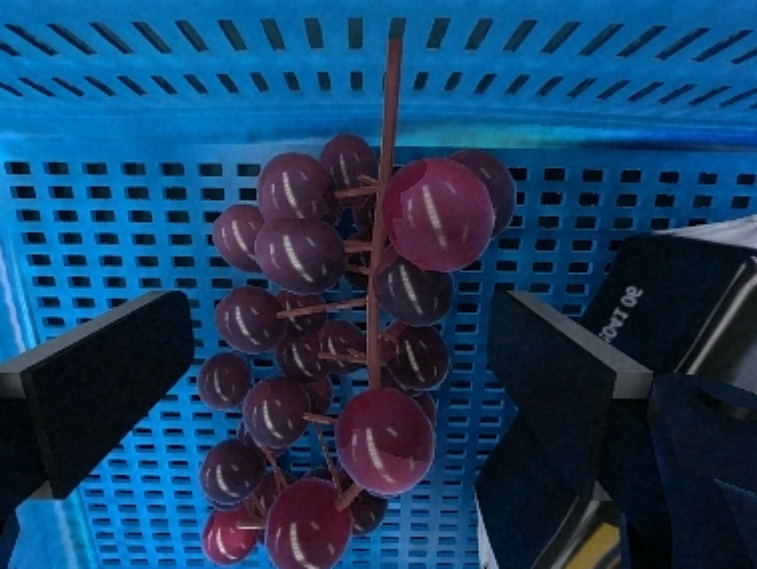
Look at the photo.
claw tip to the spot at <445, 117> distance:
6 cm
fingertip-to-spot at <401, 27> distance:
9 cm
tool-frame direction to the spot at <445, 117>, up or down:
up
